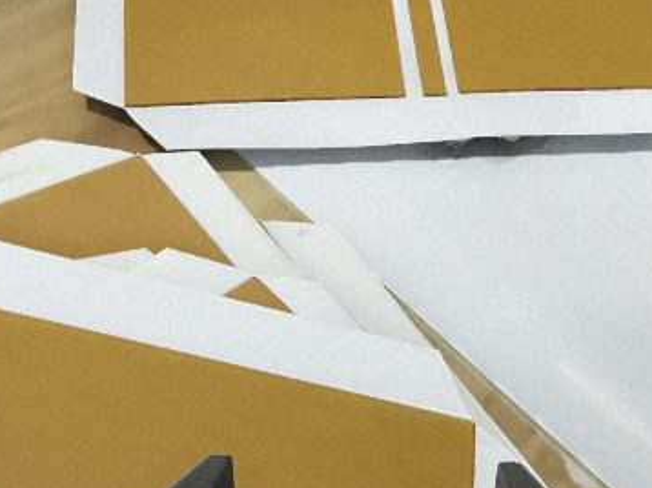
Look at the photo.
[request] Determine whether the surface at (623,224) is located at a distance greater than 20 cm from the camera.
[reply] yes
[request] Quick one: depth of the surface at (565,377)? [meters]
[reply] The camera is 0.345 m from the surface at (565,377).
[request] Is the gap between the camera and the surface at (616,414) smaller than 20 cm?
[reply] no
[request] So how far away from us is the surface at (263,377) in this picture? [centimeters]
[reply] Estimated at 23.3 cm.
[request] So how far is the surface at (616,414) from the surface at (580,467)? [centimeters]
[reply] roughly 2.7 cm
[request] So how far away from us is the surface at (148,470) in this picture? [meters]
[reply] It's about 0.211 m away.
